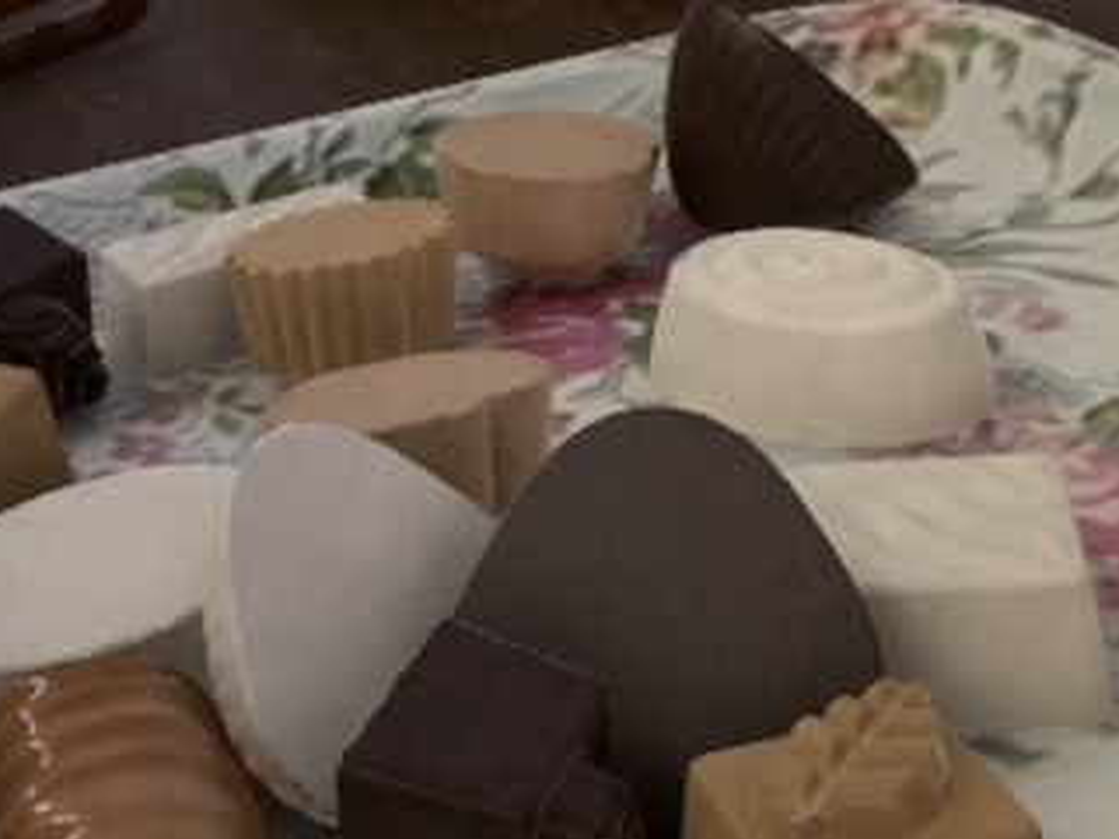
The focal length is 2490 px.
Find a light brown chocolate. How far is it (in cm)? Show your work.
Position in the image: (547, 221)
Endpoints: (440, 194), (649, 194)
Apparent size = 649 - 440 = 209 px
True size ≈ 2.5 cm
Depth = focal length · true size / apparent size = 2490 · 2.5 / 209 = 29.8 cm
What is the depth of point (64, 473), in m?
0.25
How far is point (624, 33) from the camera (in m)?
0.40
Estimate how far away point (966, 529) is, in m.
0.21
